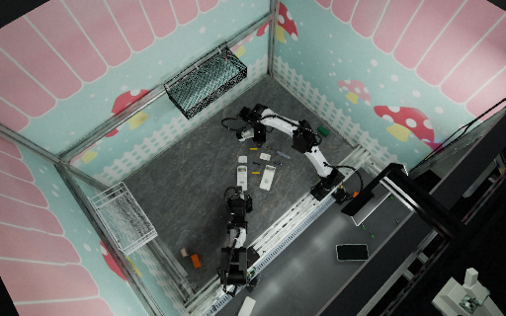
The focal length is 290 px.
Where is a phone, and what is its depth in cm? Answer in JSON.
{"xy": [344, 254], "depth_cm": 139.4}
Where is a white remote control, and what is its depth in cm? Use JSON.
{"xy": [264, 182], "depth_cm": 153.5}
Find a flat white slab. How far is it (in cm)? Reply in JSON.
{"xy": [243, 311], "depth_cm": 130.7}
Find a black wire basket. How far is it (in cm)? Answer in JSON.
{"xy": [244, 74], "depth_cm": 137.7}
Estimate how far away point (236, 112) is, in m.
1.725
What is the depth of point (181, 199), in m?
1.524
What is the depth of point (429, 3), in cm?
86.1
